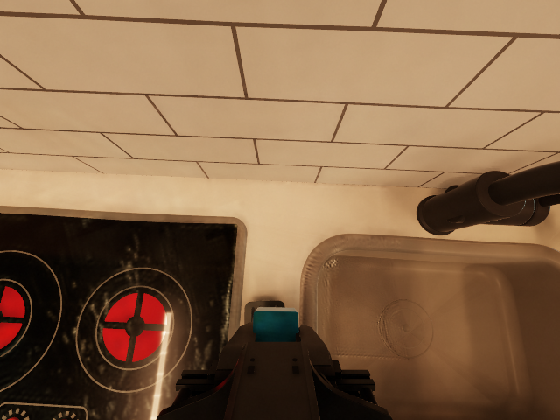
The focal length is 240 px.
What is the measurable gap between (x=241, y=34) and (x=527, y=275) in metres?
0.325

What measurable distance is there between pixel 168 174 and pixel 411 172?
21.2 cm

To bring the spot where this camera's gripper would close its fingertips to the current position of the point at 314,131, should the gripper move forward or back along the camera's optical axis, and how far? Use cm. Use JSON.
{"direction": "back", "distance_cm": 2.3}

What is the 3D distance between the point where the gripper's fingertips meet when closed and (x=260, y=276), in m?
0.051

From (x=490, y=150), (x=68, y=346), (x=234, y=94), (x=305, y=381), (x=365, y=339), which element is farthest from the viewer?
(x=365, y=339)

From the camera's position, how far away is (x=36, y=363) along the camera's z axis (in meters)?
0.184

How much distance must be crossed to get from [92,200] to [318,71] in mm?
228

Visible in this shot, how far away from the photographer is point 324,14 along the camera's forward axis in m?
0.078

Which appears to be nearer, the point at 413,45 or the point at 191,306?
the point at 413,45

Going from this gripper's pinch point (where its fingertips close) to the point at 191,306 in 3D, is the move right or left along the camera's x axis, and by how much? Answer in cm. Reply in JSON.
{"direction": "left", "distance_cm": 6.9}

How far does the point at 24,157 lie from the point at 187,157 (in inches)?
5.60

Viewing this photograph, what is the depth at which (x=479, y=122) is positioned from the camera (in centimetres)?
12.8

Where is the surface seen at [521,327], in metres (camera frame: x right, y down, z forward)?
(0.248, 0.120, 0.245)

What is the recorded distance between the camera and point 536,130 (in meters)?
0.133

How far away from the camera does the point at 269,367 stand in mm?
87

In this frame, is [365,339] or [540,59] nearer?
[540,59]

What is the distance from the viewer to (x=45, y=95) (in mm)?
123

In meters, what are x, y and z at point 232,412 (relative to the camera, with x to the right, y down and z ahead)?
(-0.014, 0.059, 0.069)

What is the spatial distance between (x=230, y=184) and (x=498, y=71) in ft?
0.618

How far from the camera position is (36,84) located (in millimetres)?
115

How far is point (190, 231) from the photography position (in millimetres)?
210

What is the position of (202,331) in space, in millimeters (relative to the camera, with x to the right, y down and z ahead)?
(-61, 96, 190)

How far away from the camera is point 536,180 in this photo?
0.127 metres

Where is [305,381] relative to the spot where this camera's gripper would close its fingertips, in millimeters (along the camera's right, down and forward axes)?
(11, -30, -87)

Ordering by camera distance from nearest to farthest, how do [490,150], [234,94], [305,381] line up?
[305,381] < [234,94] < [490,150]

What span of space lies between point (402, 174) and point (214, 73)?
164 mm
